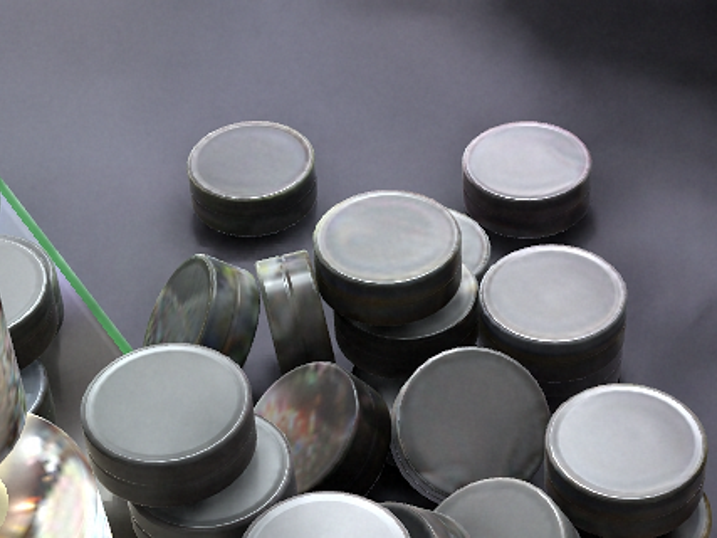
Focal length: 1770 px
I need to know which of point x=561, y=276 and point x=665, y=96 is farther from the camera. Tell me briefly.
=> My answer is point x=665, y=96.
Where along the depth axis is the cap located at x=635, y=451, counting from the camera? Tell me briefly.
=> It's roughly 14.3 inches from the lens.
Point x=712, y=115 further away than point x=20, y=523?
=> yep
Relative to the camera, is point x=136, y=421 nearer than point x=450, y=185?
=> yep
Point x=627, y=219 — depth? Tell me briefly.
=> Looks like 18.0 inches.
